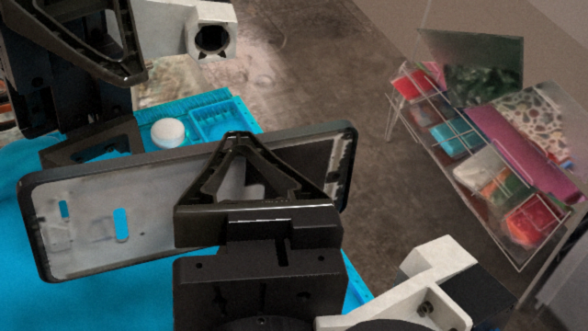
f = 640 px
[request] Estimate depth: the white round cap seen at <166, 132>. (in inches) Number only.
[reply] 24
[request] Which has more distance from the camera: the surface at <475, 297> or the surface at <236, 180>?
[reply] surface at <236, 180>
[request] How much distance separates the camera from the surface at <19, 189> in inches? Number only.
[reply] 11
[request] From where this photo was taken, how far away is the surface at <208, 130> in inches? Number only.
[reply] 25
